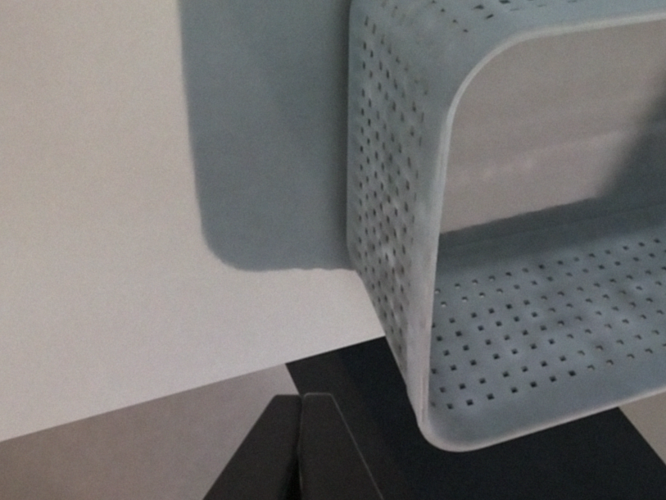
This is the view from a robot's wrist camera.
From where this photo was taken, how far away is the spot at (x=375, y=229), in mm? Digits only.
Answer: 212
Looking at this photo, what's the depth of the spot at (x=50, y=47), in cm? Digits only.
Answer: 19.2
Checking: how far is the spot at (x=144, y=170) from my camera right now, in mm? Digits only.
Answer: 214
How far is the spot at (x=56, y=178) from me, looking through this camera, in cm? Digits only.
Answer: 20.8
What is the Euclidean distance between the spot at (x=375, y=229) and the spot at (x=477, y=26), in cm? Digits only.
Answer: 6.3
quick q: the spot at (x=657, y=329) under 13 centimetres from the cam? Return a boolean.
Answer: false
